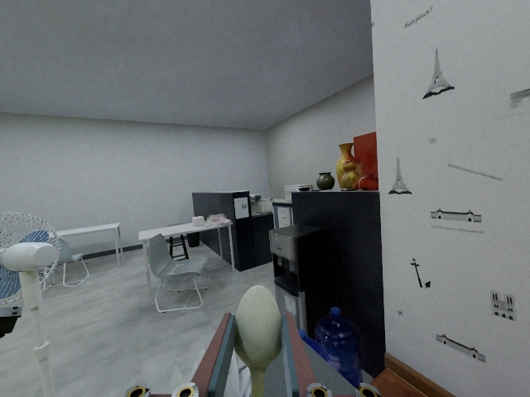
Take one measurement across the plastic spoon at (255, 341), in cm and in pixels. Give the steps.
True span ≈ 3.1 cm
Opposite edges: (234, 341), (281, 341)
Span in the image = 281 - 234 = 47 px
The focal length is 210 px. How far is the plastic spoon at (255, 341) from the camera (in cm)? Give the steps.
Depth = focal length × true span / span in the image = 210 × 3.1 / 47 = 13.9 cm
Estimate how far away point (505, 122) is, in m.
0.746
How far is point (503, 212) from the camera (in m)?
0.772
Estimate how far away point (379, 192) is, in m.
1.164
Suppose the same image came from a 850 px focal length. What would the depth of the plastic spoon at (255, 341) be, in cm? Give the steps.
Depth = focal length × true span / span in the image = 850 × 3.1 / 47 = 56.1 cm
